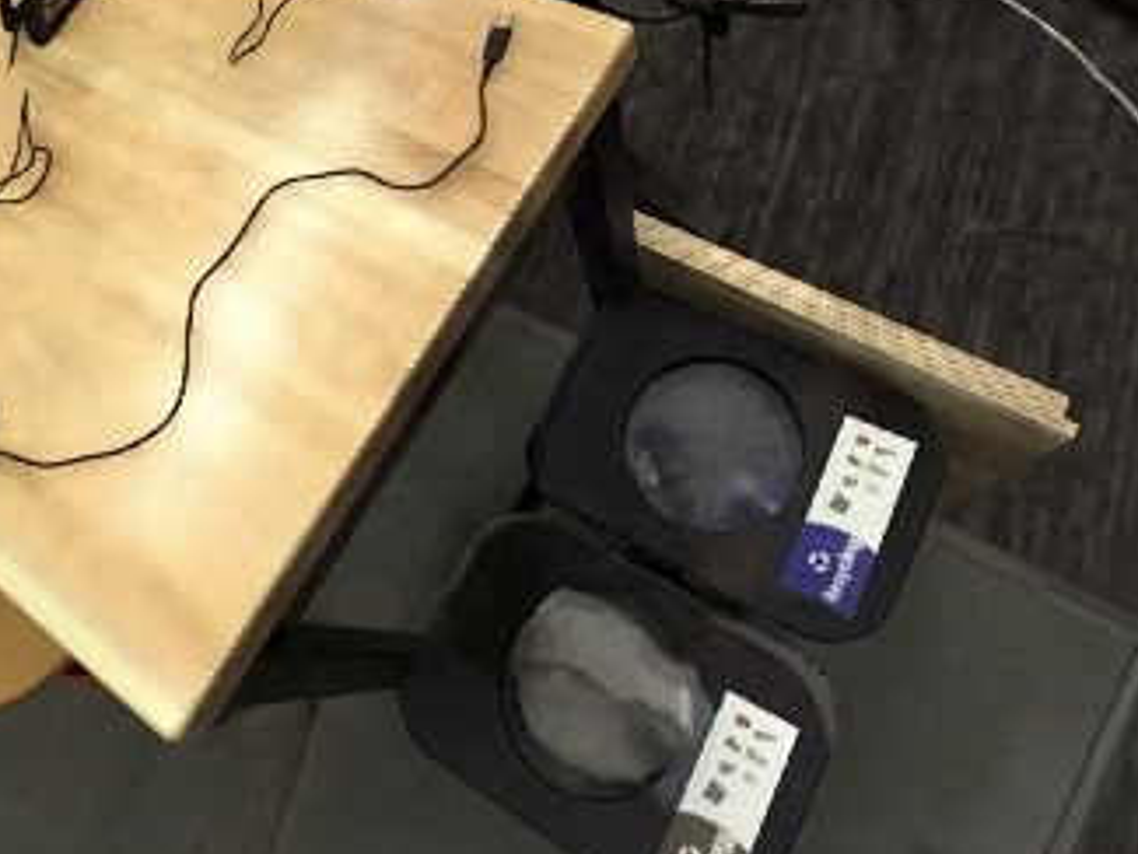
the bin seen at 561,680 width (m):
0.21
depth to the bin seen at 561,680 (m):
0.90
